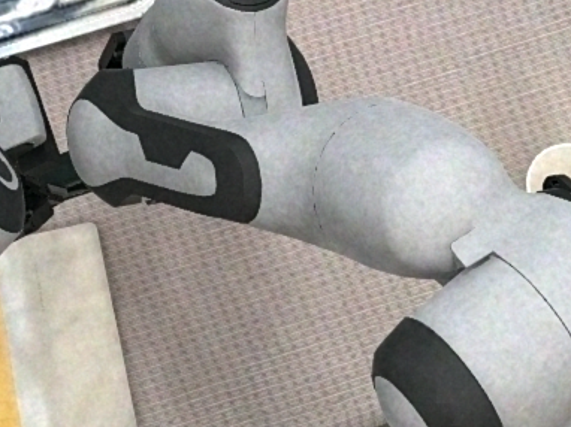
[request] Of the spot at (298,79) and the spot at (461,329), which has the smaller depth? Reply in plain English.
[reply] Pretty sure it's the spot at (461,329).
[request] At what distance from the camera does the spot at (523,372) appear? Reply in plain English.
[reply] About 1.67 meters from the camera.
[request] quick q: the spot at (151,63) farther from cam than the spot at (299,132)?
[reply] Yep
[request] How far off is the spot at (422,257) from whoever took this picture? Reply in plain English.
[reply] 1.72 meters.
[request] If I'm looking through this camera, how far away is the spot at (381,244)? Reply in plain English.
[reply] About 1.73 meters from the camera.
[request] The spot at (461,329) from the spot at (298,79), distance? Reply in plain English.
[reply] 0.40 meters or so.
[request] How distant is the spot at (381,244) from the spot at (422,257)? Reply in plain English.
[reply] 0.03 meters or so.
